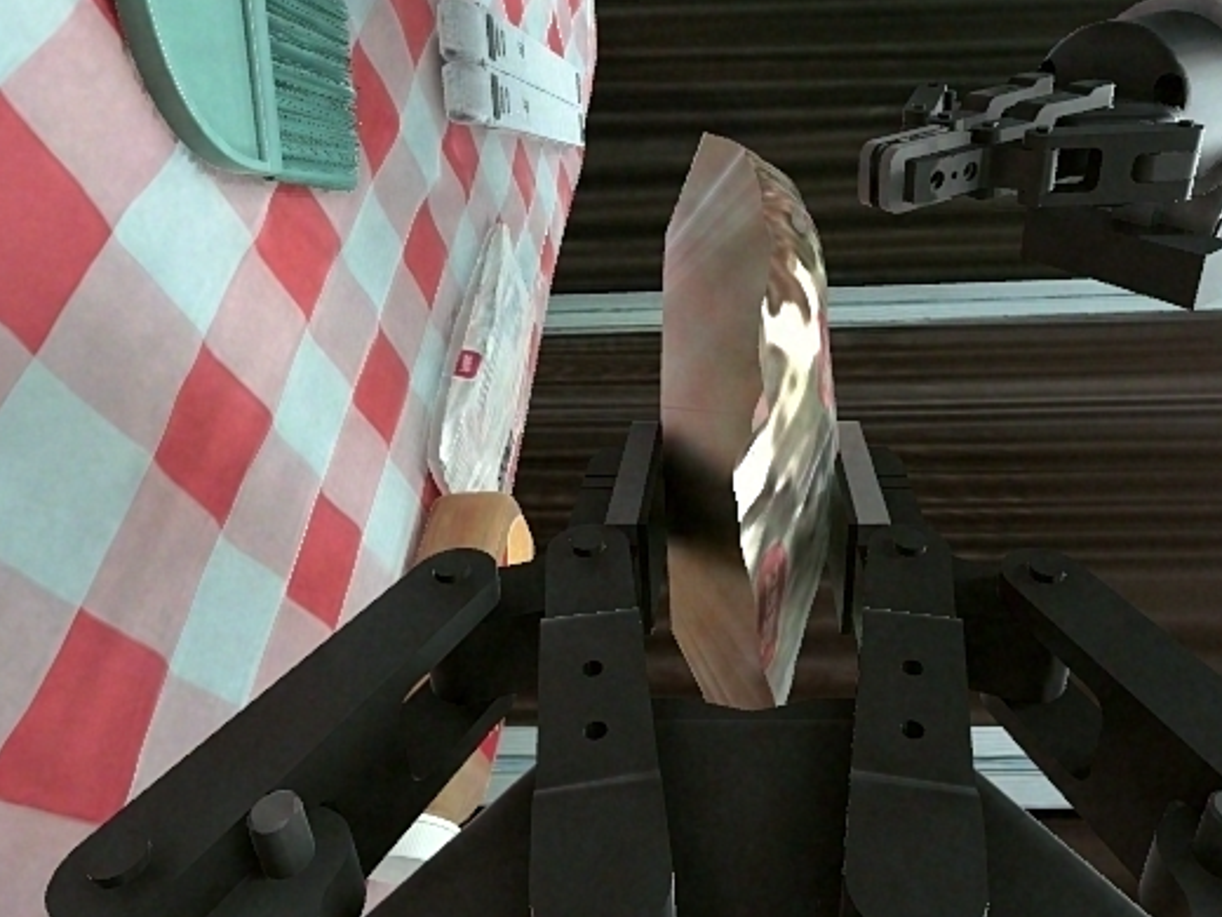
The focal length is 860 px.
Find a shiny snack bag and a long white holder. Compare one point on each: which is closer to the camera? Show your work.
Shiny snack bag: pixel (720, 438), depth ≈ 12.8 cm
Long white holder: pixel (548, 90), depth ≈ 58.3 cm
Comparison: 12.8 < 58.3
Answer: shiny snack bag
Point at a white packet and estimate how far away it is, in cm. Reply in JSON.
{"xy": [485, 356], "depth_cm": 44.1}
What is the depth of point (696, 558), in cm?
15.0
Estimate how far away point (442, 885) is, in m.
0.081
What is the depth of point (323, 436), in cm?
31.2
